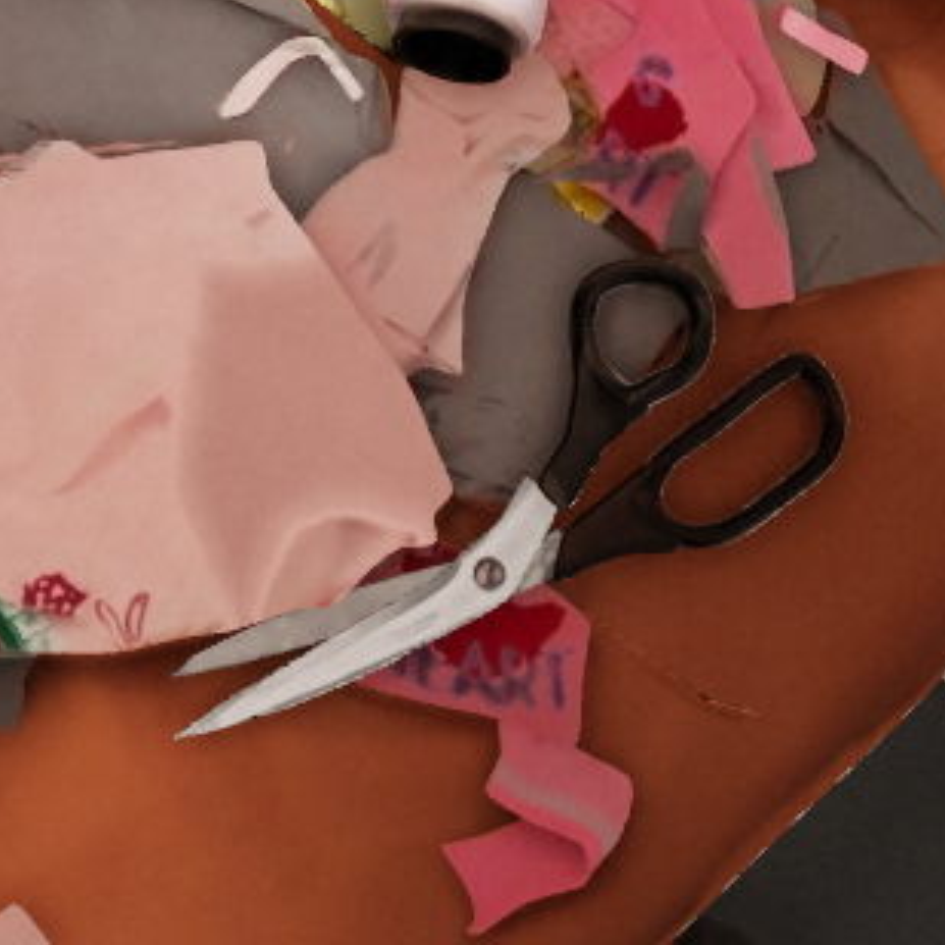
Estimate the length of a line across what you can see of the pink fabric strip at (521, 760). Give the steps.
Actual span ≈ 7.7 cm
Endpoints: (461, 627), (578, 886)
Span in the image = √((578 - 461)² + (886 - 627)²) = 284 px
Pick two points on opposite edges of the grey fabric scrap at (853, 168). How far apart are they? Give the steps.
Actual span ≈ 5.8 cm
Endpoints: (831, 86), (882, 275)
Span in the image = √((882 - 831)² + (275 - 86)²) = 196 px
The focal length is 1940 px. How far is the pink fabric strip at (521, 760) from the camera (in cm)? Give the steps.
Depth = focal length · actual span / span in the image = 1940 · 7.7 / 284 = 52.6 cm
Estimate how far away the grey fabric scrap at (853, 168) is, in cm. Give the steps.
Depth = focal length · actual span / span in the image = 1940 · 5.8 / 196 = 57.4 cm
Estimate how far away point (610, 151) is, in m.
0.557
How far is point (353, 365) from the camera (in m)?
0.530
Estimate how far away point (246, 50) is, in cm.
54.5
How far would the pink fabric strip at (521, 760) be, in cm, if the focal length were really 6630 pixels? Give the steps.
Depth = focal length · actual span / span in the image = 6630 · 7.7 / 284 = 179.8 cm
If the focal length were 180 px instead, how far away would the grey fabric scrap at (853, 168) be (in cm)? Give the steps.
Depth = focal length · actual span / span in the image = 180 · 5.8 / 196 = 5.3 cm
